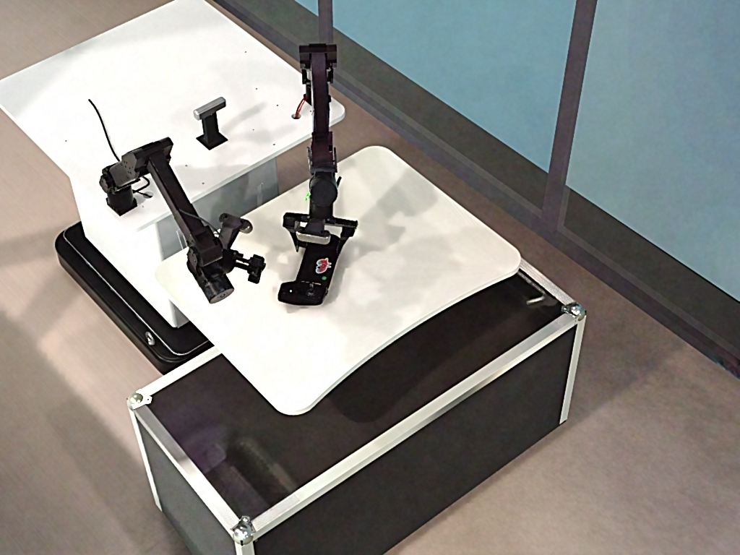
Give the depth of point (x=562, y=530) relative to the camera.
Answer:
about 3.07 m
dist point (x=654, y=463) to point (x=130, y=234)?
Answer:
about 1.58 m
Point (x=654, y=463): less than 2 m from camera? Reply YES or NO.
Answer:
NO
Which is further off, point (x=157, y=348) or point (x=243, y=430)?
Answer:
point (x=157, y=348)
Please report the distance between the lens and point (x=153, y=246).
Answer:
about 3.10 m
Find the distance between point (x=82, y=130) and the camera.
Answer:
about 3.00 m
